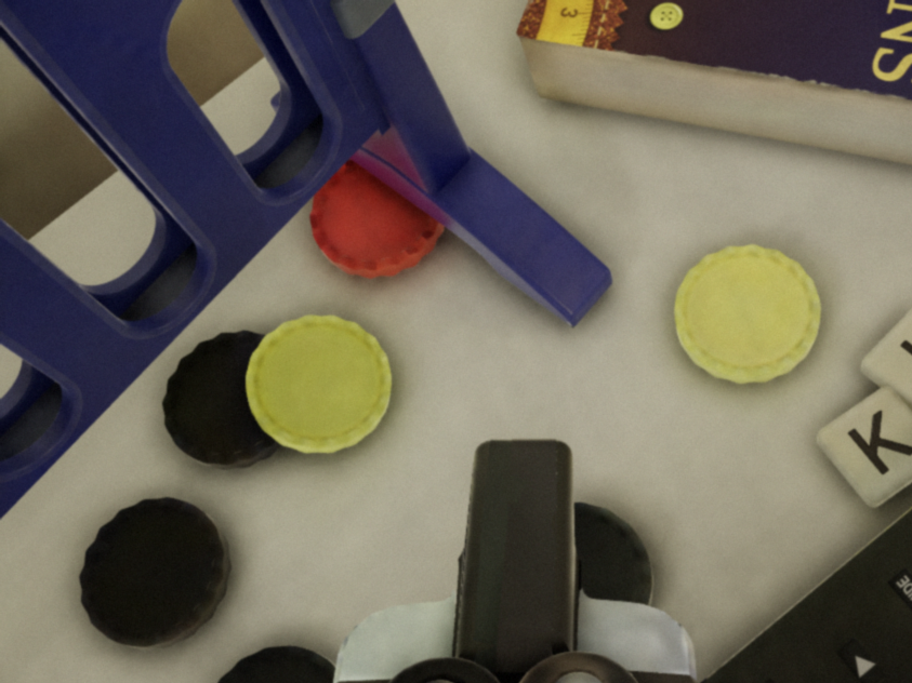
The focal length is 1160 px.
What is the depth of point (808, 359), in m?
0.26
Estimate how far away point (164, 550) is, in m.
0.25
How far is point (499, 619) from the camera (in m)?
0.12
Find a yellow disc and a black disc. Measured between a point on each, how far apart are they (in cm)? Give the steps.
Yellow disc: at (719, 312), depth ≈ 25.9 cm
Black disc: at (171, 575), depth ≈ 25.2 cm
Gap in the image plane ≈ 13.3 cm
Depth gap = 25.9 - 25.2 = 0.7 cm
Distance = √(gap in the image plane² + depth gap²) = √(13.3² + 0.7²) = 13.3 cm
